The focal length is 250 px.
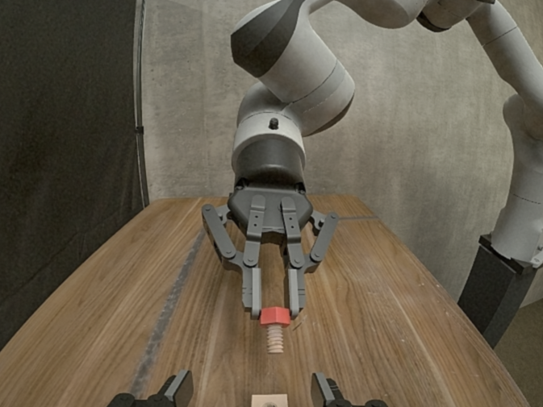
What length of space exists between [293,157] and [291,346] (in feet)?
0.767

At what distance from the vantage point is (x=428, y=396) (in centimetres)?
18.6

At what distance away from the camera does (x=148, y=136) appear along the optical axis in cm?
84.3

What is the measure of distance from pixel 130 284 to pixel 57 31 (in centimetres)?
58.0

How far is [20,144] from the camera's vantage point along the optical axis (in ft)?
0.936

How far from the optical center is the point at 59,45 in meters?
0.338

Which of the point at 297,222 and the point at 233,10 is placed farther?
the point at 233,10

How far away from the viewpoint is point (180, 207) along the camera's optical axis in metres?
0.791

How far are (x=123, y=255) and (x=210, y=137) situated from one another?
1.663ft

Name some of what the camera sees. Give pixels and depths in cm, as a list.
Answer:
- red screw [268,316]: 16.8 cm

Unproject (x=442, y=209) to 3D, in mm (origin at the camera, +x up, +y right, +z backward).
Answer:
(-22, 728, -904)

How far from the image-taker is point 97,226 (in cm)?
55.4

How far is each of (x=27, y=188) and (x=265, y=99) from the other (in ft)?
1.492

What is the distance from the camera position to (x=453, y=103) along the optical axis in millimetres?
763

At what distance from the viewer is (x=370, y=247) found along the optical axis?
20.82 inches

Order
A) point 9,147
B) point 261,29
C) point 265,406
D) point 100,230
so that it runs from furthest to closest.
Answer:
point 100,230 → point 9,147 → point 261,29 → point 265,406

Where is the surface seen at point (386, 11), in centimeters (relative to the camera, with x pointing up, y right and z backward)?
(28.7, 17.4, -27.4)

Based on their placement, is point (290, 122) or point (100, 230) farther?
point (100, 230)
